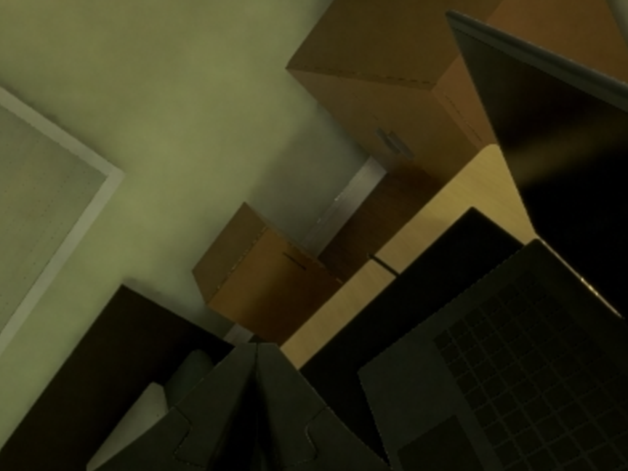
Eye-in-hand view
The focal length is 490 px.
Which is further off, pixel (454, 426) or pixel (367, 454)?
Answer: pixel (454, 426)
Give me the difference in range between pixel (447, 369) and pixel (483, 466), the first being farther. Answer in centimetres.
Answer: 8.0
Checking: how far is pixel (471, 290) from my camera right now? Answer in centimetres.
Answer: 50.2
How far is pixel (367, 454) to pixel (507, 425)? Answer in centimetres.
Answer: 38.1
